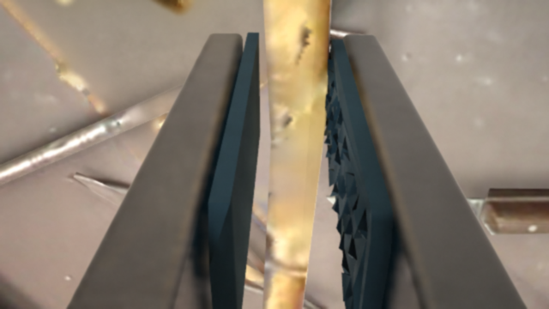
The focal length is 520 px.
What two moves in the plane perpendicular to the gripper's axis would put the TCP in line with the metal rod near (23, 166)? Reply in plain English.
The move is 8.4 cm to the left and 4.9 cm down.
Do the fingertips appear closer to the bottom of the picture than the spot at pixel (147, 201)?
No.
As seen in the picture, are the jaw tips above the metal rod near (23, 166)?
Yes.
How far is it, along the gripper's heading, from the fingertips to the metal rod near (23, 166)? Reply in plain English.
It's 4.9 cm.
